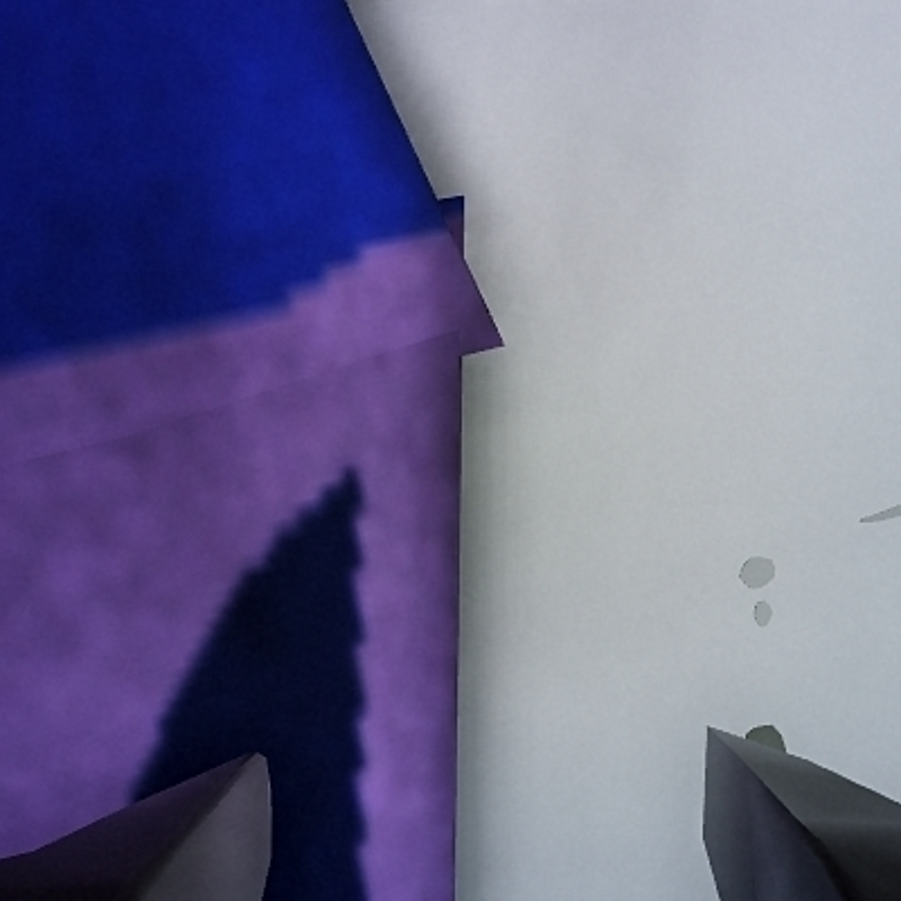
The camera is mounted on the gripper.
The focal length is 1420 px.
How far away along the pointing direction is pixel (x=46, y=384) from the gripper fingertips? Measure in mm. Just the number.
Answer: 7
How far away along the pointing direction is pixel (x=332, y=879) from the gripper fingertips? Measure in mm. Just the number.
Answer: 13
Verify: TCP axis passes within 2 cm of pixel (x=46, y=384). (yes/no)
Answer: No
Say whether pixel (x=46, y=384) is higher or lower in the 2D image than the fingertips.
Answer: Higher
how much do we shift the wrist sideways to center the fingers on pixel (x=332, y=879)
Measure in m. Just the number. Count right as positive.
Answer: -0.012
